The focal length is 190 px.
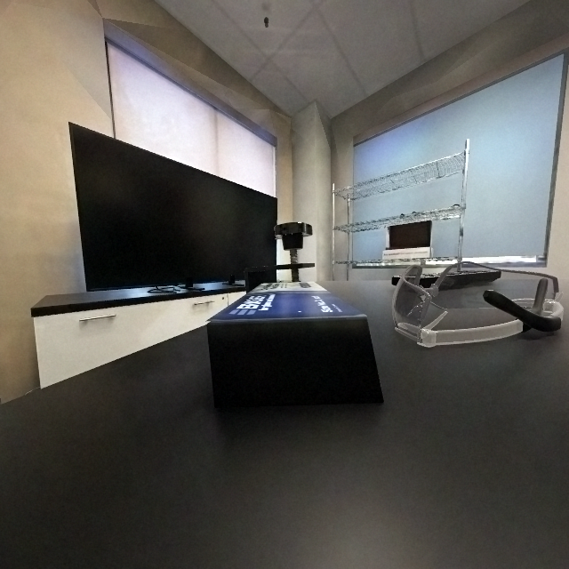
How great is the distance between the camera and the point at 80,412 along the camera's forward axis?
6.1 centimetres

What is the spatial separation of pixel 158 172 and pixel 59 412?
1577 millimetres

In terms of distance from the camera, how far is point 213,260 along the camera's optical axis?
156.0cm

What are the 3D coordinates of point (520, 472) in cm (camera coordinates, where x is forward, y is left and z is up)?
(3.9, -4.8, -3.9)

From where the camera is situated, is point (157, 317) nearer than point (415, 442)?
No

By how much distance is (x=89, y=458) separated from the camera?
0.046 metres

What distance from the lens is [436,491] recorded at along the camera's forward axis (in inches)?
1.44

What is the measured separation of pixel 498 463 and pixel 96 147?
1.623 metres

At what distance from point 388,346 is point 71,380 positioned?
14.6 centimetres

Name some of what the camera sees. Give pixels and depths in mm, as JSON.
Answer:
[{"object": "whiteboard eraser", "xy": [298, 343], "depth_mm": 57}, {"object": "clear safety glasses", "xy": [461, 290], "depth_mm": 173}]

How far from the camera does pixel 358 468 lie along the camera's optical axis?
0.135ft

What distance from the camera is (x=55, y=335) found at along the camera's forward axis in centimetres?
84.7

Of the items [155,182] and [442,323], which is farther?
[155,182]

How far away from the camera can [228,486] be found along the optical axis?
1.52 inches

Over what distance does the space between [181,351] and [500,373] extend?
141 millimetres

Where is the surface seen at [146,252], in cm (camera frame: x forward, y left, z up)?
(121.9, 88.4, 20.2)

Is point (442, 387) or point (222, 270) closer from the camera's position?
point (442, 387)

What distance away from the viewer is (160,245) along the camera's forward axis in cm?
127.3
